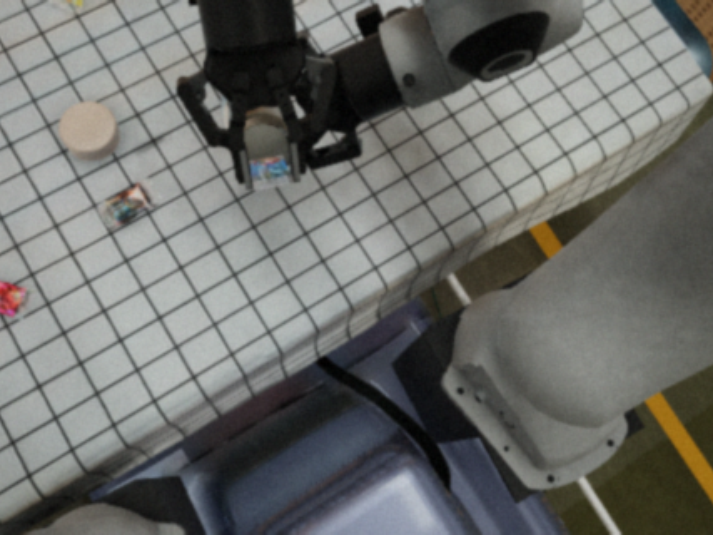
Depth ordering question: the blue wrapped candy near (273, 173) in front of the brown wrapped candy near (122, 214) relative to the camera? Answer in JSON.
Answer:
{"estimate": true}
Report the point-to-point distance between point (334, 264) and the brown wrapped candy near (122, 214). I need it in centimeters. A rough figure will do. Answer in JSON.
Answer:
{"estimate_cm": 25}
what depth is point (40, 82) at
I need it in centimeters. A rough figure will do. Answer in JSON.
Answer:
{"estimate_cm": 86}
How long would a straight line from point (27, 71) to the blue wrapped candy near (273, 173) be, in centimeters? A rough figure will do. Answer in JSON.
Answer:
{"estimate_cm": 41}
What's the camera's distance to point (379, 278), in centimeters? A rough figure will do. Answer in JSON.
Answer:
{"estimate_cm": 83}
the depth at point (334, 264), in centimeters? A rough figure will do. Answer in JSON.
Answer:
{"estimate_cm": 83}
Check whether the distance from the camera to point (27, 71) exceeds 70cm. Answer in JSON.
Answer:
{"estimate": true}
